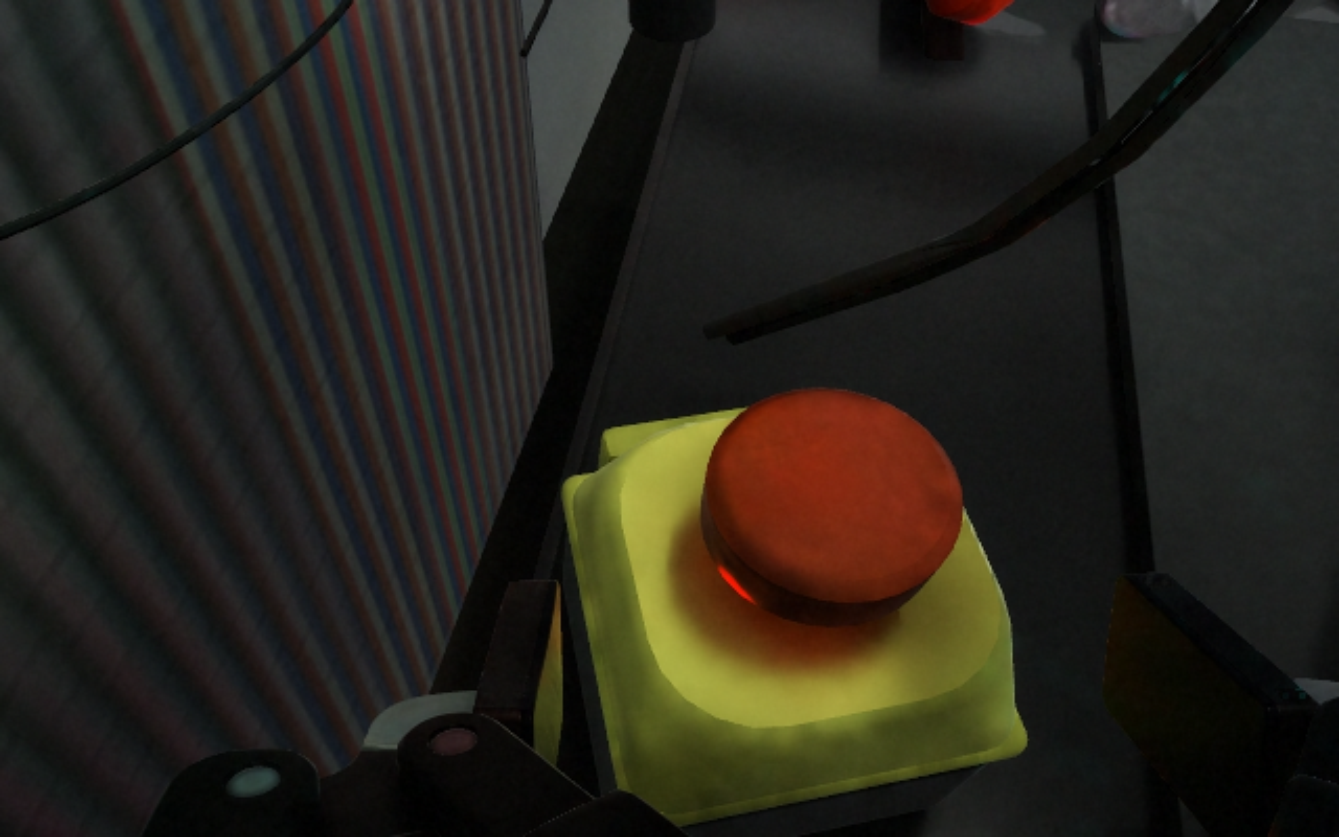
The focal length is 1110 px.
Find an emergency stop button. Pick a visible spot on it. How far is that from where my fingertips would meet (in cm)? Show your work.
Where the fingertips would meet: pixel (825, 602), depth ≈ 17.0 cm
Emergency stop button: pixel (825, 695), depth ≈ 19.0 cm
Forward = object depth − fingertip depth = 19.0 − 17.0 = 2.0 cm
Right of the fingertips ≈ 0.3 cm
Down from the fingertips ≈ 1.9 cm
Distance = √(forward² + right² + down²) = √(2.0² + 0.3² + 1.9²) = 2.8 cm
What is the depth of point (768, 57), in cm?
42.3
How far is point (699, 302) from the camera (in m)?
0.343
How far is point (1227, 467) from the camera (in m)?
0.294
